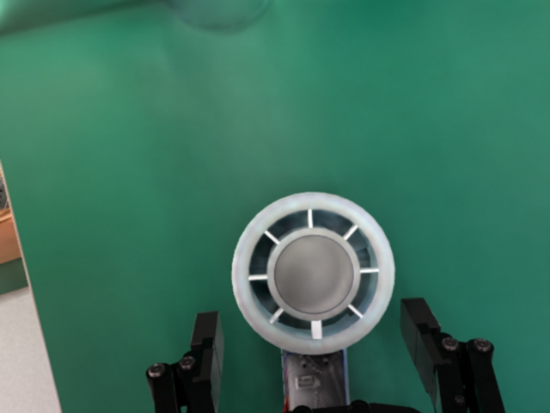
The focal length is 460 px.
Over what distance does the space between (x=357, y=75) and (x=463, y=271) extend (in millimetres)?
112

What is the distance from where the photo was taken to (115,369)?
219 millimetres

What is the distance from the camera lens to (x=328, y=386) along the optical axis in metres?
0.178

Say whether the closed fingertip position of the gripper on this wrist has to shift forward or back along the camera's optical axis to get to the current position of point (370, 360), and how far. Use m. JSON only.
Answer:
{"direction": "forward", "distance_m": 0.040}

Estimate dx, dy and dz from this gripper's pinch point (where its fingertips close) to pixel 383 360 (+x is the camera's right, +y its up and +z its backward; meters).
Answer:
(0.038, -0.029, -0.040)

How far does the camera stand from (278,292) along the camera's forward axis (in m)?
0.163

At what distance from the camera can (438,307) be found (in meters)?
0.224

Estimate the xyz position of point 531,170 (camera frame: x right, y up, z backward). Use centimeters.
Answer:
(12.9, 1.8, -23.2)

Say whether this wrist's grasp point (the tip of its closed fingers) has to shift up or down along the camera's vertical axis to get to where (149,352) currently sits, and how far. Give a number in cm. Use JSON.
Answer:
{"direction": "down", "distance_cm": 2.6}

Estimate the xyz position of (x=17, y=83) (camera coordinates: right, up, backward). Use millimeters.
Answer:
(-132, 63, -235)

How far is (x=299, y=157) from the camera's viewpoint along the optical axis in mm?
232

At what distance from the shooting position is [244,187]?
0.754ft

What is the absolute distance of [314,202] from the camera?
0.162m

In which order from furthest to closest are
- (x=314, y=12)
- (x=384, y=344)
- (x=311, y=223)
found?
1. (x=314, y=12)
2. (x=384, y=344)
3. (x=311, y=223)

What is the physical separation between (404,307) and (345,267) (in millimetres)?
31

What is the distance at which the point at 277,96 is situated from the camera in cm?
23.6

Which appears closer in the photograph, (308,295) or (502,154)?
(308,295)

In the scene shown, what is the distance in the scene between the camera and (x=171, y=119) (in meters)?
0.234

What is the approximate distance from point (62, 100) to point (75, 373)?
13.5cm

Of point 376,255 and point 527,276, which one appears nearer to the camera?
point 376,255

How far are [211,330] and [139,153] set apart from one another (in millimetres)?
108

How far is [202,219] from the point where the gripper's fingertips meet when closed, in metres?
0.078

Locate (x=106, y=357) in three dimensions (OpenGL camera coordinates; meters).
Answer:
(-0.080, -0.072, -0.219)

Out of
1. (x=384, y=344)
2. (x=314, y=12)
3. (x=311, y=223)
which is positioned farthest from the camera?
(x=314, y=12)

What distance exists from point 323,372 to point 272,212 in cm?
6.6

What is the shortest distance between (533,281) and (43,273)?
23.9 cm

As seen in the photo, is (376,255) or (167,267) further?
(167,267)
